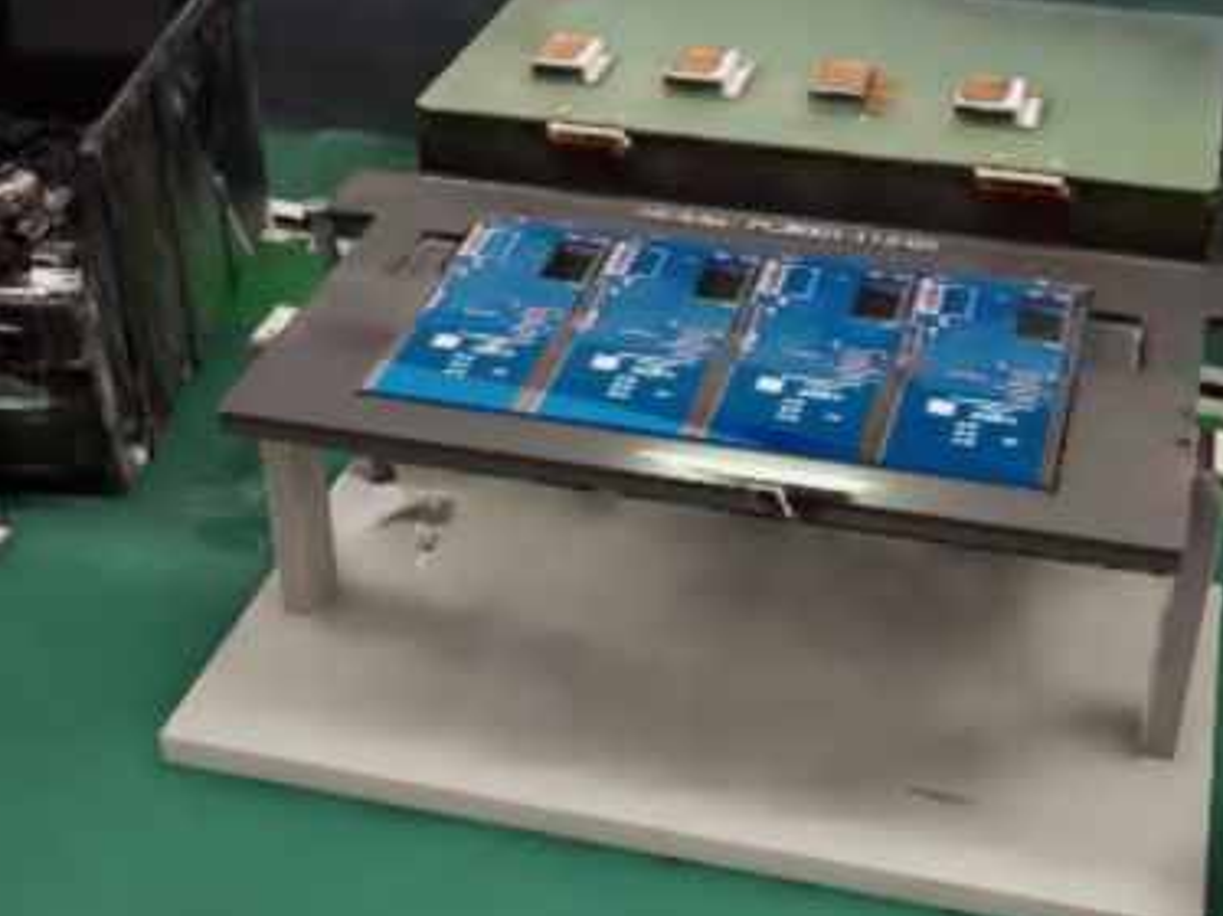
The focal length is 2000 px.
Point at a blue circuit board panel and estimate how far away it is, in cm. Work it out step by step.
Location: (972, 387)
Endpoints: (423, 297), (1069, 389)
Size in the image = sqrt((1069 - 423)^2 + (389 - 297)^2) = 653 px
Real size ≈ 18.3 cm
Distance = focal length * real size / size in the image = 2000 * 18.3 / 653 = 56.0 cm
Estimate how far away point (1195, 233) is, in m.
0.59
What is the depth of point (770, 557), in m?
0.65
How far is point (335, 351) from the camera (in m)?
0.55
